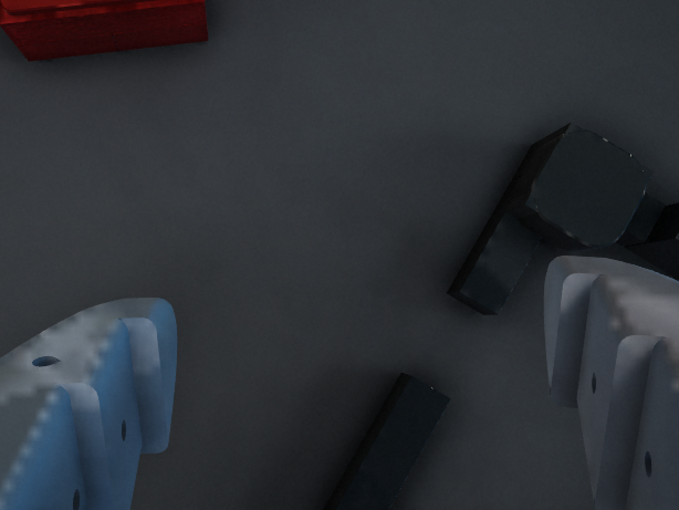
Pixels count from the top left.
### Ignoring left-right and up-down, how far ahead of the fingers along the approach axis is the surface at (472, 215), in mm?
80 mm.

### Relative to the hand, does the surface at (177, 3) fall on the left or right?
Left.

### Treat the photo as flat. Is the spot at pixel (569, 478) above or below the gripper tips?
Below.

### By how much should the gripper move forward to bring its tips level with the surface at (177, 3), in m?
0.074 m.

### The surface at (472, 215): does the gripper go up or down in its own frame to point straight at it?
Down.

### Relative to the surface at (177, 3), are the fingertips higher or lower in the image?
Lower.

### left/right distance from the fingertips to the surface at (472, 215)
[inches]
1.1 in to the right.

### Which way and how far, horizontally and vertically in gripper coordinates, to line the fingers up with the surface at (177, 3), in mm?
23 mm to the left and 16 mm up.

